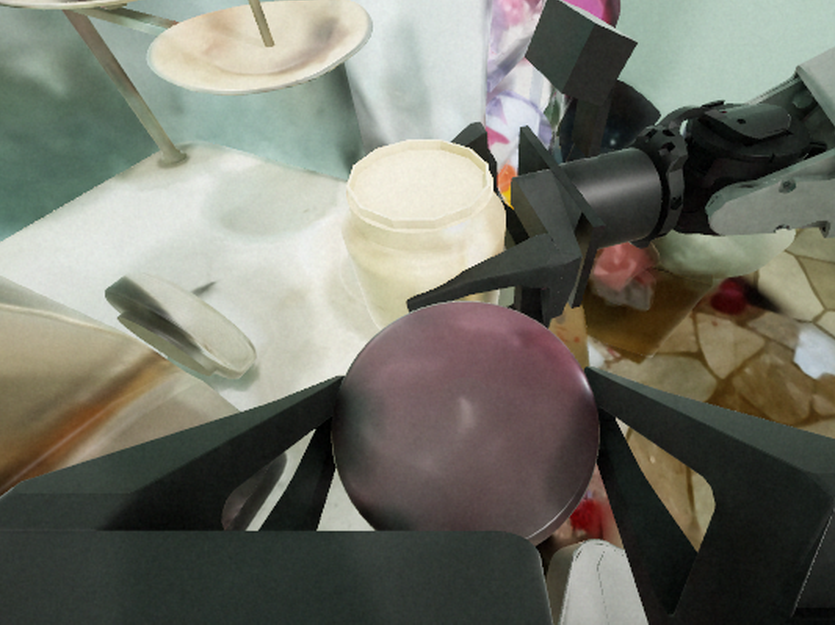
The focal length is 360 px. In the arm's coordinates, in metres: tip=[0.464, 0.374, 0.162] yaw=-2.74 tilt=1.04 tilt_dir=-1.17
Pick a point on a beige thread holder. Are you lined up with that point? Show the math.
Beige thread holder: pixel (332, 30)
Spot straight below the gripper: (464, 467)
Gap right in the image ≈ -0.084 m
Gap up in the image ≈ 0.225 m
Image right, in the arm's axes = (cos(yaw), sin(yaw)) = (cos(-2.74), sin(-2.74)) = (-0.920, -0.391)
Image up, in the arm's axes = (-sin(yaw), cos(yaw)) = (0.391, -0.920)
Move = gap right × image right + gap up × image up = -0.084 × (-0.920, -0.391) + 0.225 × (0.391, -0.920) = (0.165, -0.174) m
New position = tip + move = (0.464, 0.374) + (0.165, -0.174) = (0.629, 0.200) m
Distance to move = √(0.165² + (-0.174)²) = 0.240 m
Lined up (within 0.02 m)? 0.240 ≥ 0.02, so no
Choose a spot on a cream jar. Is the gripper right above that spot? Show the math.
Cream jar: pixel (437, 202)
Spot straight below the gripper: (464, 467)
Gap right in the image ≈ -0.014 m
Gap up in the image ≈ 0.096 m
Image right, in the arm's axes = (cos(yaw), sin(yaw)) = (cos(-2.74), sin(-2.74)) = (-0.920, -0.391)
Image up, in the arm's axes = (-sin(yaw), cos(yaw)) = (0.391, -0.920)
Move = gap right × image right + gap up × image up = -0.014 × (-0.920, -0.391) + 0.096 × (0.391, -0.920) = (0.050, -0.083) m
New position = tip + move = (0.464, 0.374) + (0.050, -0.083) = (0.514, 0.291) m
Distance to move = √(0.050² + (-0.083)²) = 0.097 m
Lined up (within 0.02 m)? 0.097 ≥ 0.02, so no
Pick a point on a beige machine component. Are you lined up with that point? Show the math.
Beige machine component: pixel (177, 334)
Spot straight below the gripper: (464, 467)
Gap right in the image ≈ -0.136 m
Gap up in the image ≈ 0.039 m
Image right, in the arm's axes = (cos(yaw), sin(yaw)) = (cos(-2.74), sin(-2.74)) = (-0.920, -0.391)
Image up, in the arm's axes = (-sin(yaw), cos(yaw)) = (0.391, -0.920)
Move = gap right × image right + gap up × image up = -0.136 × (-0.920, -0.391) + 0.039 × (0.391, -0.920) = (0.140, 0.017) m
New position = tip + move = (0.464, 0.374) + (0.140, 0.017) = (0.604, 0.391) m
Distance to move = √(0.140² + 0.017²) = 0.141 m
Lined up (within 0.02 m)? 0.141 ≥ 0.02, so no
